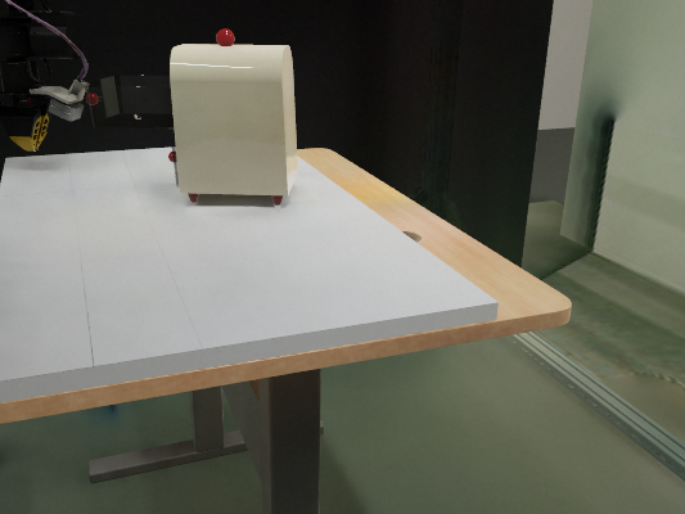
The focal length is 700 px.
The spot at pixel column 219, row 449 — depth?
about 146.3 cm
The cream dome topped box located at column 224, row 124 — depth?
about 95.9 cm
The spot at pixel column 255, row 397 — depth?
about 92.2 cm
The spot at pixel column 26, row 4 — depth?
about 111.2 cm
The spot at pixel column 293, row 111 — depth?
about 105.2 cm
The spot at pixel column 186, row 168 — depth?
about 98.5 cm
